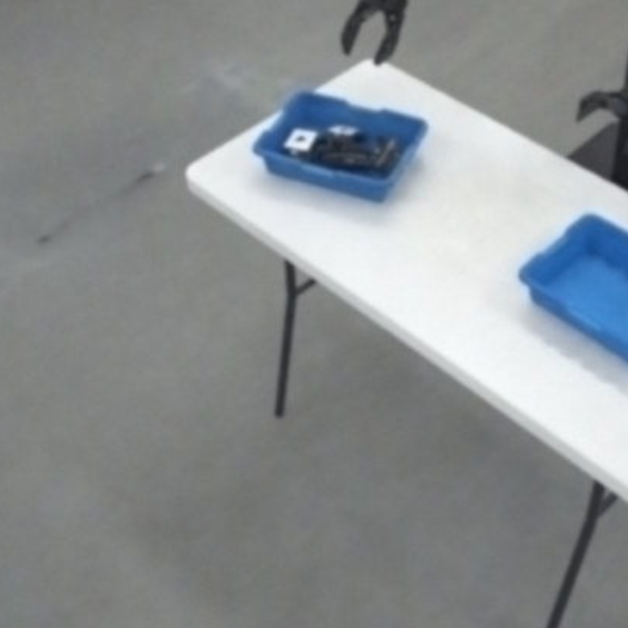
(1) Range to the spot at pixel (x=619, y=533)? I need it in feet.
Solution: Somewhere near 8.3 feet.
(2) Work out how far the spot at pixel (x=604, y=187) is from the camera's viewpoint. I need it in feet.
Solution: 7.2 feet, roughly.
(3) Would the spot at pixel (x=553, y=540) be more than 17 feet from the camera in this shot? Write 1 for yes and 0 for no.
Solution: 0
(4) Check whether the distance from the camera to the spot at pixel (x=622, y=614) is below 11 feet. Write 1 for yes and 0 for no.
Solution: 1
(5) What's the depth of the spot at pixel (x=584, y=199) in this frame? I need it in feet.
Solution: Somewhere near 7.2 feet.
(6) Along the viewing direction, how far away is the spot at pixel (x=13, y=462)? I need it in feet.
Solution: 9.1 feet, roughly.
